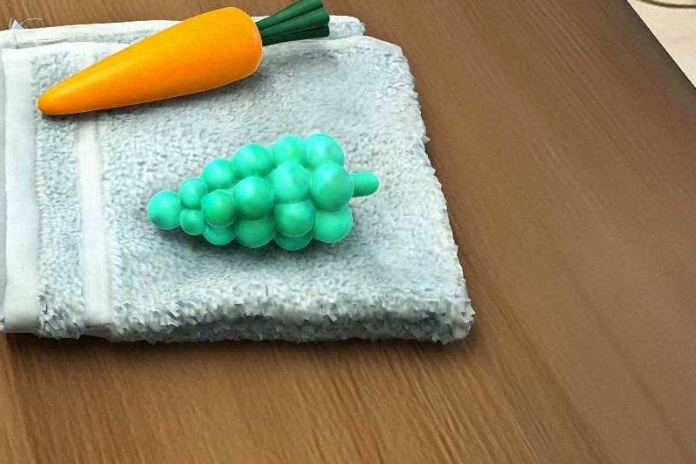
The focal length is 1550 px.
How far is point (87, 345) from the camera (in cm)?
56.5
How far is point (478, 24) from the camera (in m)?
0.73
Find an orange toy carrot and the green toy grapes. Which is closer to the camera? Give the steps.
Orange toy carrot: at (201, 38), depth ≈ 62.3 cm
Green toy grapes: at (272, 183), depth ≈ 56.1 cm
Comparison: 56.1 < 62.3
Closer: green toy grapes
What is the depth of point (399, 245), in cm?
59.0
